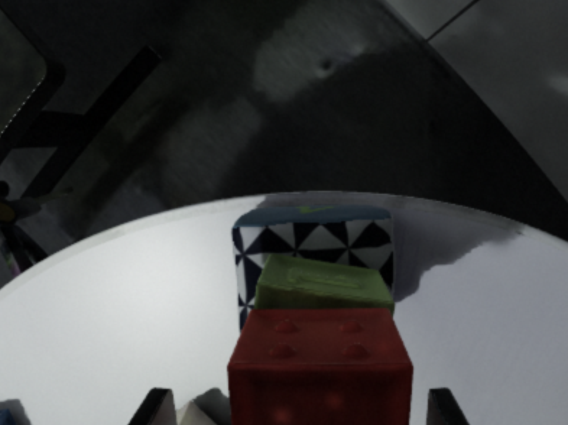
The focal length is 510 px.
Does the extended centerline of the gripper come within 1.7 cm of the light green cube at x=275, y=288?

No.

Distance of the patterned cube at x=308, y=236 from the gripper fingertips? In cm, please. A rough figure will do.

9 cm.

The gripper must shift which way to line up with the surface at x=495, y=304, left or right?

Right.

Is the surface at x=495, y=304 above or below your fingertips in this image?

Above.

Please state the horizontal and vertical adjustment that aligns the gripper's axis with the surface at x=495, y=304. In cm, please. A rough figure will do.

Right 13 cm / down 2 cm.

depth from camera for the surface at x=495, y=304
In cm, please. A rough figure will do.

33 cm.

